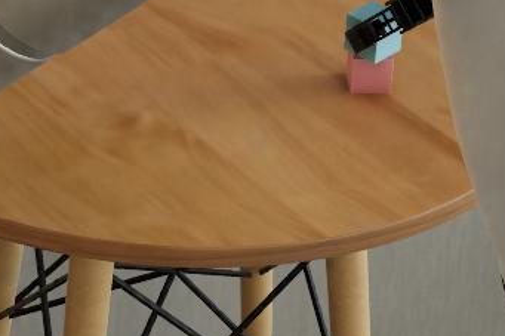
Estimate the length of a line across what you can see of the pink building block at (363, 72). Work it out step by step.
True size ≈ 3.5 cm
Edges: (346, 72), (392, 72)
Size in pixels = 392 - 346 = 46 px
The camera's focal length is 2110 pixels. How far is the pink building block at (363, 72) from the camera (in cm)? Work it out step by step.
Distance = focal length × true size / size in pixels = 2110 × 3.5 / 46 = 160.5 cm
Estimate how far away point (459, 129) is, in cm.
92.8
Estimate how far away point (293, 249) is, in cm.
139.5
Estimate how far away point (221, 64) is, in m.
1.582
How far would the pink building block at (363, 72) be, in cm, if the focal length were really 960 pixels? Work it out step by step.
Distance = focal length × true size / size in pixels = 960 × 3.5 / 46 = 73.0 cm
